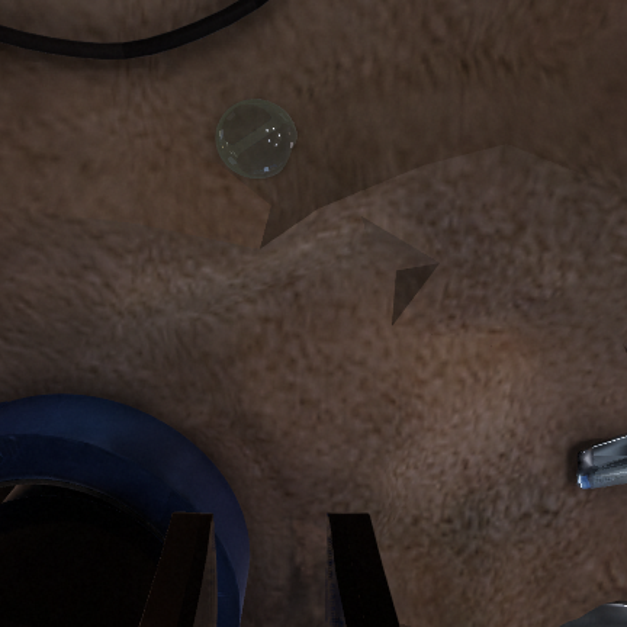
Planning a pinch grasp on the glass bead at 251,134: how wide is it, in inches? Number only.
0.8
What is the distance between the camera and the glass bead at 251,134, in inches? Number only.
5.8
